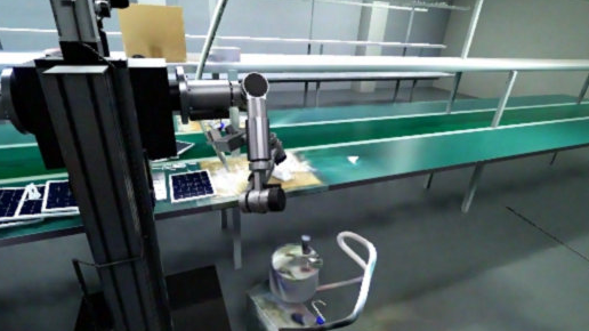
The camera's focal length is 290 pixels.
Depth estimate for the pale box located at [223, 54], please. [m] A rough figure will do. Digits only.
1.3

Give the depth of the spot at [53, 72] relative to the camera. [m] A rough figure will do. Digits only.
0.4

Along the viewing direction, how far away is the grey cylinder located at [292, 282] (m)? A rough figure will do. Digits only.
1.1

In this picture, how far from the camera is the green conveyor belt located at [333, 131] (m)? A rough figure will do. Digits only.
1.9

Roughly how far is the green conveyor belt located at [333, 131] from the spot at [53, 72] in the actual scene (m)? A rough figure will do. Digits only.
1.6

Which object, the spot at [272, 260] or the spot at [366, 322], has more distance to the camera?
spot at [366, 322]

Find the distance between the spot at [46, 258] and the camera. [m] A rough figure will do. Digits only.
1.7

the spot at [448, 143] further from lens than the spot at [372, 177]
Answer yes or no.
yes

